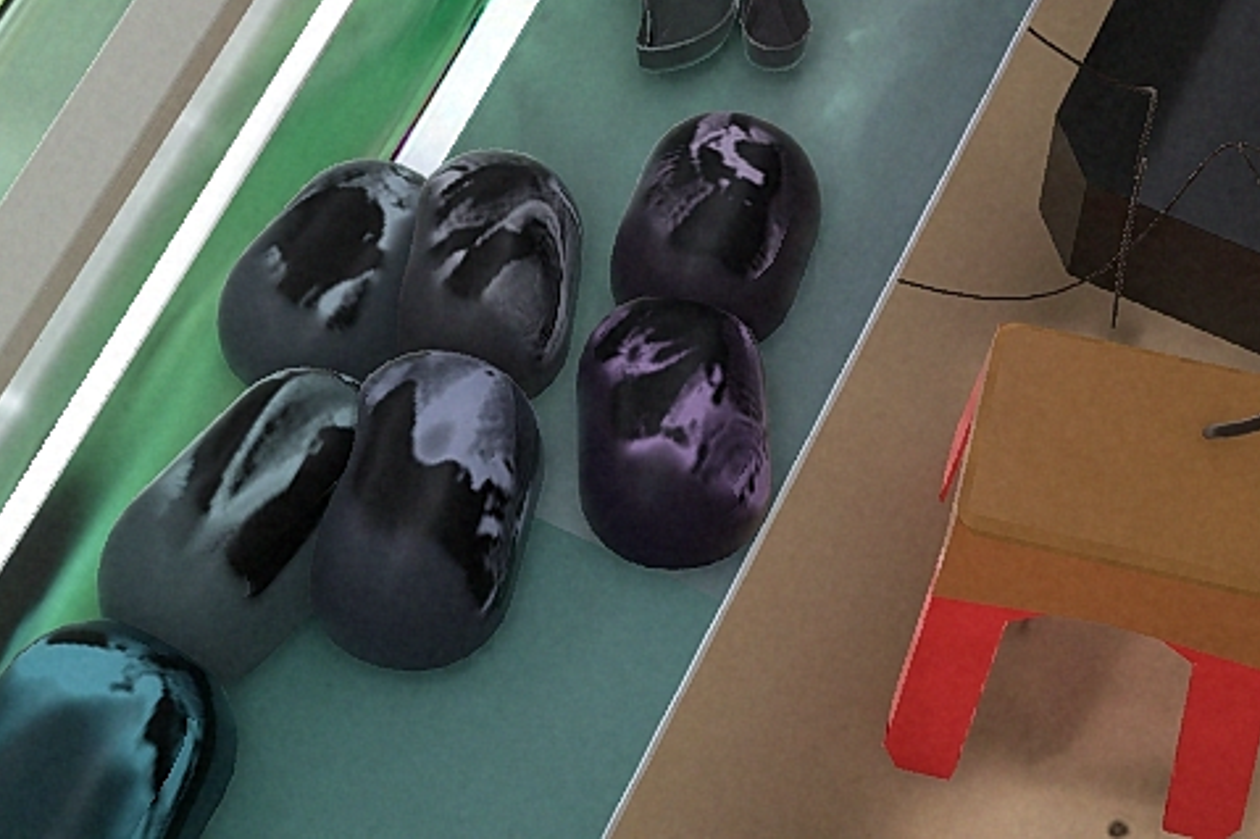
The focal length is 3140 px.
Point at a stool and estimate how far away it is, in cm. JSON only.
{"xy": [1203, 522], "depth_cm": 283.0}
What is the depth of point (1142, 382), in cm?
289.5
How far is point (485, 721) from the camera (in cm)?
250.0
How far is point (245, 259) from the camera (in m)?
2.62
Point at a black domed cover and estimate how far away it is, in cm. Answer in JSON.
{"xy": [253, 477], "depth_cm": 246.7}
